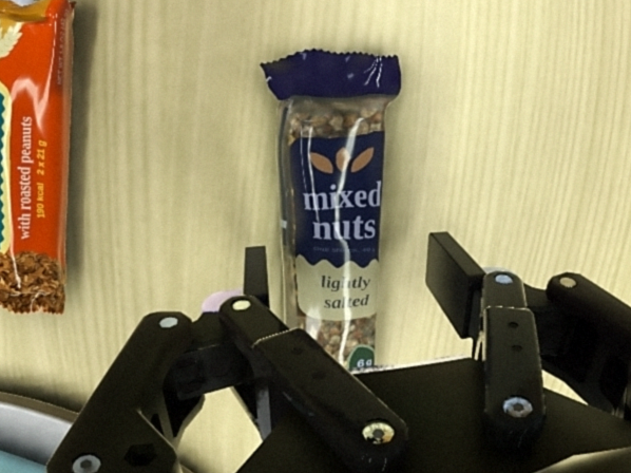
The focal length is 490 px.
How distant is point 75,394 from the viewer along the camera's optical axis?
20.0 cm

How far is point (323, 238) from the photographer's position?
169 mm

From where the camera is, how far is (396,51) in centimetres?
16.9

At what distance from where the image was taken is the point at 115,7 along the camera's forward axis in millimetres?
148

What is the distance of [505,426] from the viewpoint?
7.4 cm

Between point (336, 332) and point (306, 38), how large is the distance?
0.109 metres

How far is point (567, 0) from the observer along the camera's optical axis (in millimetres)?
170

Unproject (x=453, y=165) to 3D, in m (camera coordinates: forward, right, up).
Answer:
(0.187, 0.055, 0.028)

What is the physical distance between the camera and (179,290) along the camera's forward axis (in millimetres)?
189

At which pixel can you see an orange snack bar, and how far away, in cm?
[14,256], 15.0 cm

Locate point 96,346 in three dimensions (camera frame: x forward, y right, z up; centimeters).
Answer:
(19.3, -9.4, -4.9)

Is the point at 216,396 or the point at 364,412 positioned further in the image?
the point at 216,396

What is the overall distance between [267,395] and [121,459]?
3.6cm

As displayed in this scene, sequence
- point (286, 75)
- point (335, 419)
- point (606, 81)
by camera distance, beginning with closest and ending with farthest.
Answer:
point (335, 419), point (286, 75), point (606, 81)

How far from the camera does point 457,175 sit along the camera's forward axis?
0.189 meters

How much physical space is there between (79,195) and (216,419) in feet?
0.392

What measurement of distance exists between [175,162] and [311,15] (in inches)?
2.86

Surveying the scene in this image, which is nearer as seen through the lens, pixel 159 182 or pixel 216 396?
pixel 159 182
